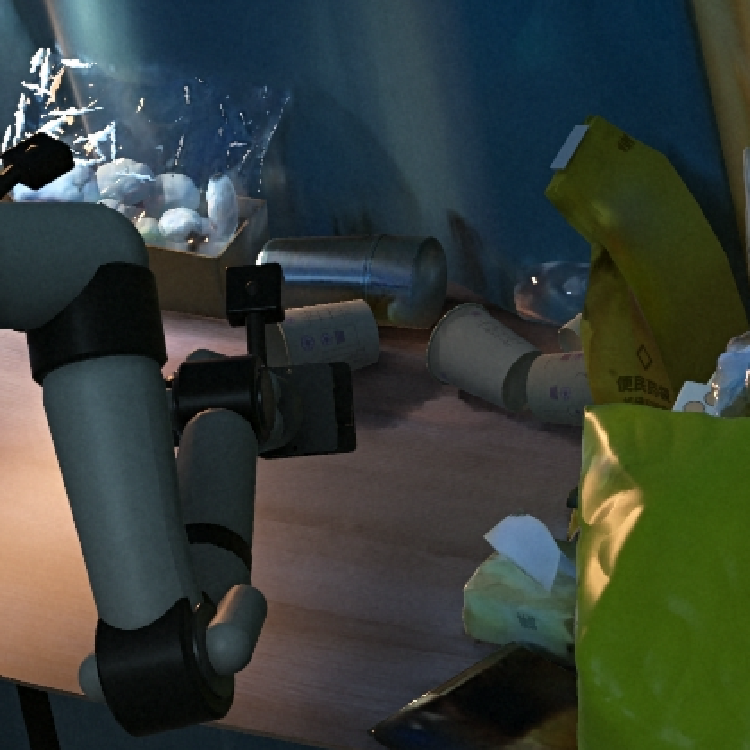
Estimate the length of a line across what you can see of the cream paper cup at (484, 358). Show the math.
Actual size ≈ 6.3 cm
Edges: (471, 393), (499, 322)
Size in the image = √((499 - 471)² + (393 - 322)²) = 76 px
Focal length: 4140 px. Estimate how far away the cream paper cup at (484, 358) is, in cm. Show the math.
Distance from the camera = focal length × actual size / size in the image = 4140 × 6.3 / 76 = 343.2 cm
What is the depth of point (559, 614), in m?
3.048
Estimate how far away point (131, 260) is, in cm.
267.0
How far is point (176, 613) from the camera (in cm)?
262.9
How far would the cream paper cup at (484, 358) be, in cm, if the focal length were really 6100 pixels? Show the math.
Distance from the camera = focal length × actual size / size in the image = 6100 × 6.3 / 76 = 505.7 cm
